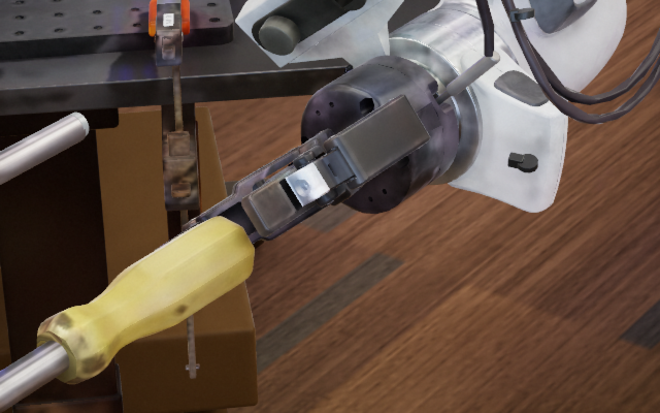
<question>Tell me the depth offset from the spot at pixel 169,133 to the spot at pixel 599,274.</question>
<answer>1.28 meters</answer>
<question>Hey, which is nearer the camera, the spot at pixel 606,306 or the spot at pixel 638,130?</question>
<answer>the spot at pixel 606,306</answer>
<question>What is the range offset of the spot at pixel 56,408 behind the spot at pixel 512,56?</question>
<answer>0.36 meters</answer>
<question>Any idea how far the spot at pixel 638,130 is from the spot at pixel 169,133?</question>
<answer>1.71 meters</answer>
